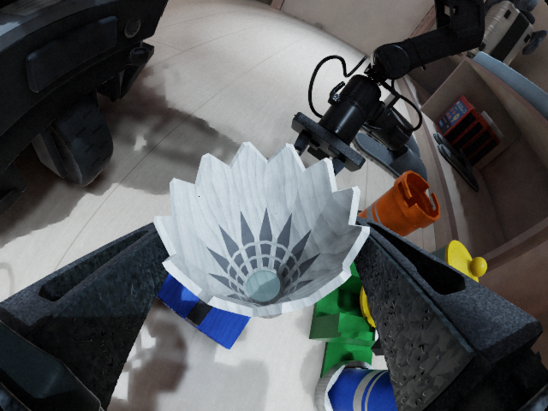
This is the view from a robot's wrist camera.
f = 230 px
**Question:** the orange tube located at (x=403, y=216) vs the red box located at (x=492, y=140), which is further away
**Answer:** the red box

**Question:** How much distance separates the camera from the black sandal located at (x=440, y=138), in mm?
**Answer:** 702 millimeters

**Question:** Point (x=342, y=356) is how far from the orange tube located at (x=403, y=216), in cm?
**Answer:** 21.3 centimeters

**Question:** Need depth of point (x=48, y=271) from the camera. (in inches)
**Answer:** 7.4 inches

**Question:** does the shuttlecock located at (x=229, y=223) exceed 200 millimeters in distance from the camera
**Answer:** no

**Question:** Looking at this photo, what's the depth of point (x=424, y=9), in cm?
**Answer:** 96.1 centimeters

